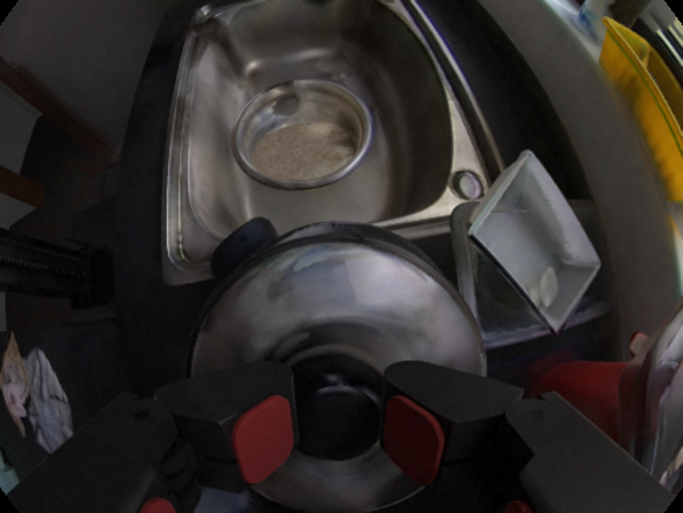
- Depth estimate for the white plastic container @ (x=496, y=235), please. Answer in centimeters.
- 23.5cm.
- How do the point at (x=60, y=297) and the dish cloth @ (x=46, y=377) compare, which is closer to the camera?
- The dish cloth @ (x=46, y=377).
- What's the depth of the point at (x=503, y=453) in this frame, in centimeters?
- 6.5cm.
